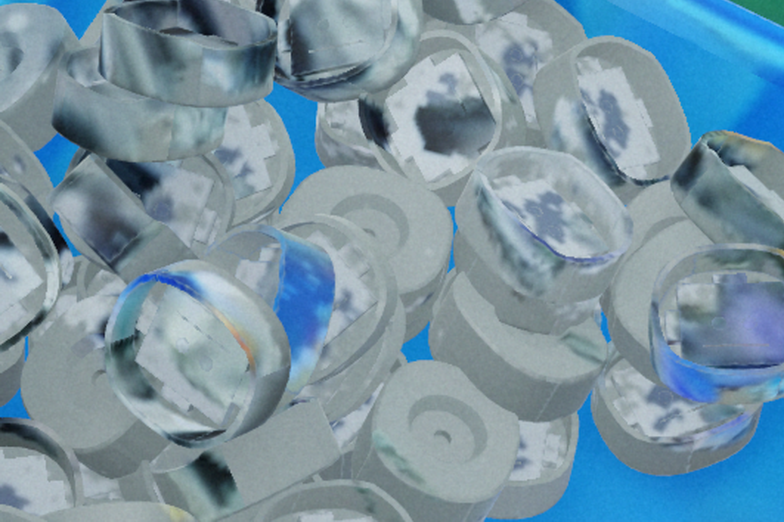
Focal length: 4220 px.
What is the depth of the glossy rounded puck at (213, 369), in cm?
70.0
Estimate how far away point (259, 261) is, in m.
0.722
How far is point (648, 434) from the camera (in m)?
0.763
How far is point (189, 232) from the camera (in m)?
0.753
